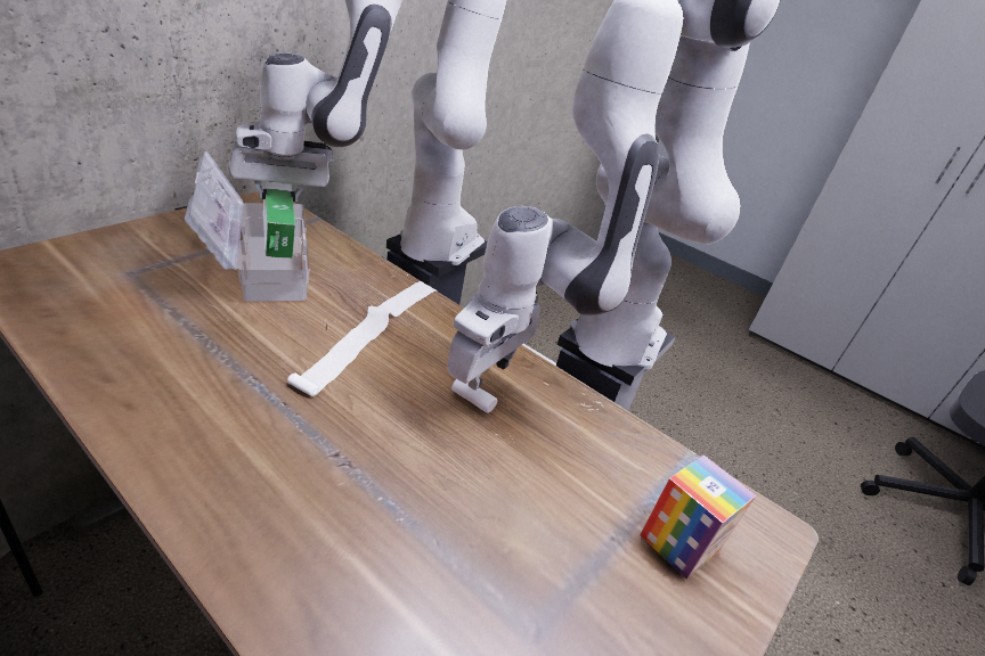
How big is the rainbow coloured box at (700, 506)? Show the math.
Physical span ~ 14.9 cm
Opposite edges: (662, 556), (727, 472)
Span in the image = sqrt((727 - 662)**2 + (556 - 472)**2) = 106 px
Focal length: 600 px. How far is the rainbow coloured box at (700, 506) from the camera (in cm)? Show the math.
Depth = focal length * physical span / span in the image = 600 * 14.9 / 106 = 84.3 cm
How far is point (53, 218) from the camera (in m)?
1.285
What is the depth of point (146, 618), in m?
1.509
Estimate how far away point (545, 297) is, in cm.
304.0
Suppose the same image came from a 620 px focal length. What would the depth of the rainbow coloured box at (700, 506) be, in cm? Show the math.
Depth = focal length * physical span / span in the image = 620 * 14.9 / 106 = 87.2 cm
